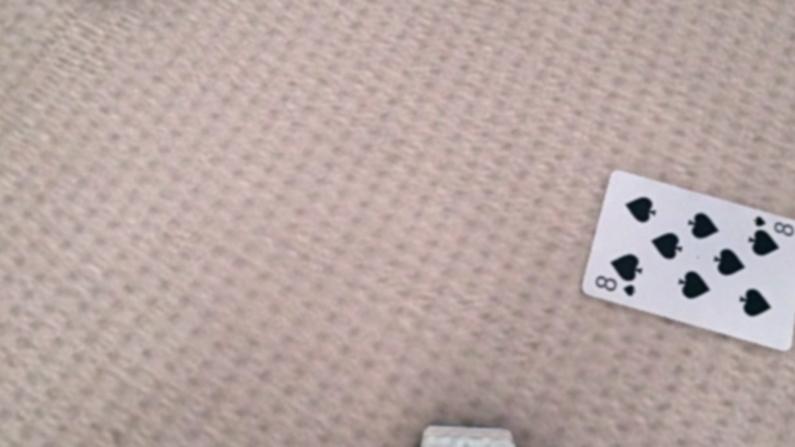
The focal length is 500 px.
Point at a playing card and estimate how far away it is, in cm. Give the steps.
Location: (740, 302)
Opposite edges: (683, 322), (718, 199)
Span in pixels = sqrt((718 - 683)^2 + (322 - 199)^2) = 128 px
Actual span: about 5.5 cm
Depth = focal length * actual span / span in pixels = 500 * 5.5 / 128 = 21.5 cm
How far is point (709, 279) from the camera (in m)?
0.210
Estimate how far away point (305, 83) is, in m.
0.235
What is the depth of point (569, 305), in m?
0.212
